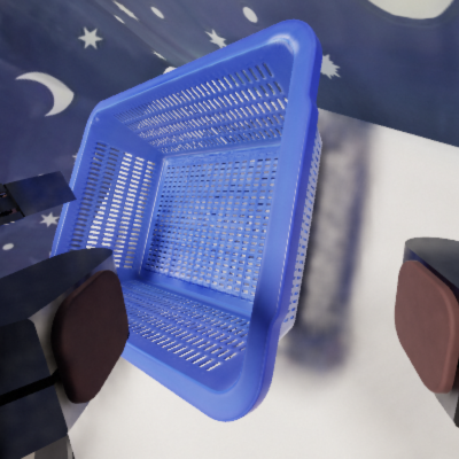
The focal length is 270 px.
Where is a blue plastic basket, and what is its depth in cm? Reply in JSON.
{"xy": [239, 393], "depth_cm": 15.0}
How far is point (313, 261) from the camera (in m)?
0.256
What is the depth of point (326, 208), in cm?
25.9
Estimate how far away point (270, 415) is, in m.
0.252
